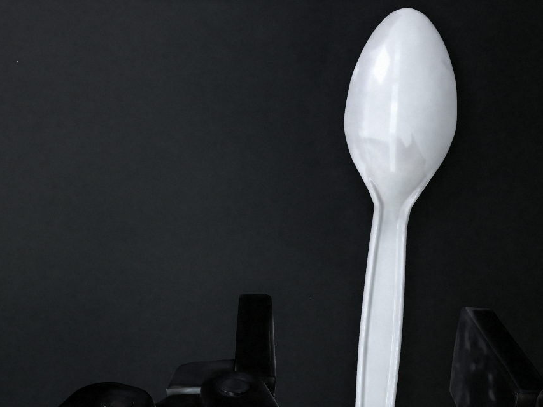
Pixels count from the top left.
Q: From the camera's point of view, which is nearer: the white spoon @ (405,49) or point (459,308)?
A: the white spoon @ (405,49)
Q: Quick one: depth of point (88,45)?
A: 207 millimetres
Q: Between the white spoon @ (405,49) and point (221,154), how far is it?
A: 59 millimetres
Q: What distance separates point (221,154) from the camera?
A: 216 millimetres
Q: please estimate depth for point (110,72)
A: 209 millimetres
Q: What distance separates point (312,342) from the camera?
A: 233 millimetres
